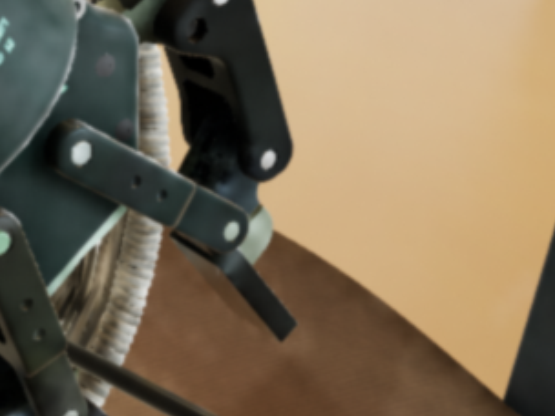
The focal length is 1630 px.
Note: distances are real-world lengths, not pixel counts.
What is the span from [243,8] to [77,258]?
6.7 centimetres

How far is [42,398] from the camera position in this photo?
368 millimetres

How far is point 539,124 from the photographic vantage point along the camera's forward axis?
2022 mm

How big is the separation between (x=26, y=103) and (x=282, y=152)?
0.098 m

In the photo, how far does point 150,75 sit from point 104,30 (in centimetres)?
13.8

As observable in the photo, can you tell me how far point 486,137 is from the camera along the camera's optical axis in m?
1.966

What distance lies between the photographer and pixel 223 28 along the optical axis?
1.193 ft

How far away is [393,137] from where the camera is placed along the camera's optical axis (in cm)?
192.4

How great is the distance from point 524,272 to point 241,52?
136.6 centimetres

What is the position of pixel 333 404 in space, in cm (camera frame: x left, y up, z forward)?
(-2.2, -7.7, 64.5)

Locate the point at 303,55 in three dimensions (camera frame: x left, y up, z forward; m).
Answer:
(-0.033, 0.194, 2.083)

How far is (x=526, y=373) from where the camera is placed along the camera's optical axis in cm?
67.4

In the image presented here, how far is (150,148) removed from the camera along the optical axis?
489mm

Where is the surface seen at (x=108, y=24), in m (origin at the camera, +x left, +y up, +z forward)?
(0.036, 0.039, 0.345)

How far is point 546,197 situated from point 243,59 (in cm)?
151.9

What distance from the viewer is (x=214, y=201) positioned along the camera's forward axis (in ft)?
1.251

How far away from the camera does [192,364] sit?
0.653 metres
